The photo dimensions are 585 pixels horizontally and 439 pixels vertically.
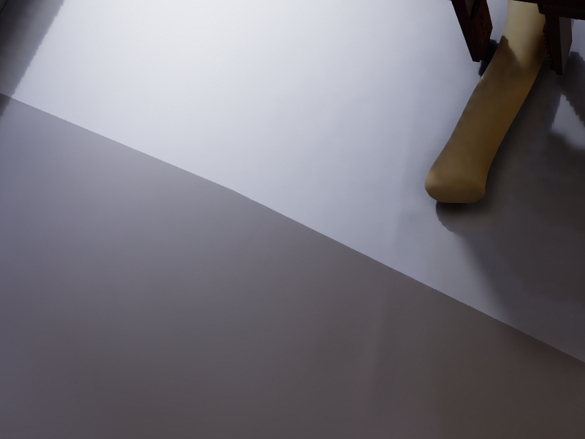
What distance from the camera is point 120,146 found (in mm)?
1288

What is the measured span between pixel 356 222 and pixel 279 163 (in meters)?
0.057

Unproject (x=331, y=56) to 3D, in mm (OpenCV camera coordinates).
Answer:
(21, -90, 1288)

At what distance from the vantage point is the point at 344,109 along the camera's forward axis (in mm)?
1271

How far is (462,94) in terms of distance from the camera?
126.2 centimetres

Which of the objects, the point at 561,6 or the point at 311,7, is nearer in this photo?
the point at 561,6

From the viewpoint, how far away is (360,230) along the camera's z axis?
48.67 inches

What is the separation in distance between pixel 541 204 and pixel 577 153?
0.114 feet

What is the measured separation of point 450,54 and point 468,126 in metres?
0.067

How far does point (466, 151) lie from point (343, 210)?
7.5 centimetres

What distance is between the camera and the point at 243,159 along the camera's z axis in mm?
1269

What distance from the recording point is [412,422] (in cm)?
118.1

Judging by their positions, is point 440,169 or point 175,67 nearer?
point 440,169

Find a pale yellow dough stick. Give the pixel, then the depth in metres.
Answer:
[492,115], 1.222 metres

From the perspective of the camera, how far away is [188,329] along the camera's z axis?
122.9 centimetres

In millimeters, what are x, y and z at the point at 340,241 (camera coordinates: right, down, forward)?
(25, 11, 1236)

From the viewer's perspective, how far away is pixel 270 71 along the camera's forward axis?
1291 millimetres
